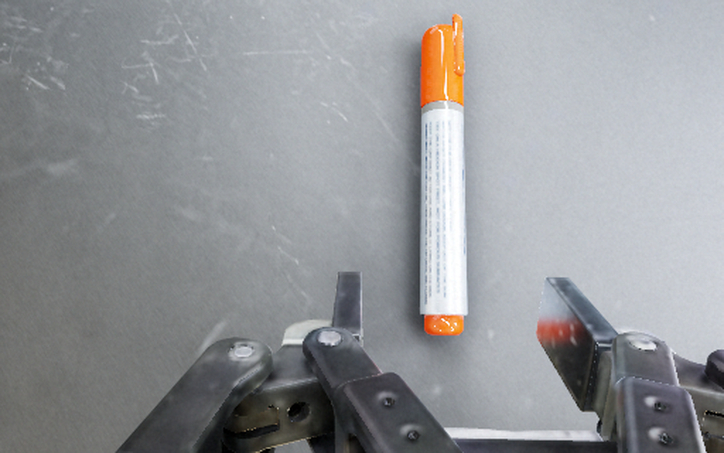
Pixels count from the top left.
> What distance separates the surface at (482, 395) from the camera? (in centimeters)
Approx. 21.9 centimetres
> Find the real distance, not the image one, between the surface at (482, 395) and the surface at (235, 288). (in centimeters)
Approx. 11.0 centimetres
> Does the surface at (416, 50) sit beyond the 60 centimetres mark from the camera?
No
> Let me know the depth of the surface at (37, 218). (in centimeters)
Approx. 23.6 centimetres
> Tell me the distance from the viewpoint to the surface at (406, 138). (in centimeters)
Approx. 23.9 centimetres
> Depth reading at the surface at (308, 58)? (in centimeters)
Approx. 24.6 centimetres
> which is deeper the surface at (235, 288) or the surface at (170, 432)
The surface at (235, 288)
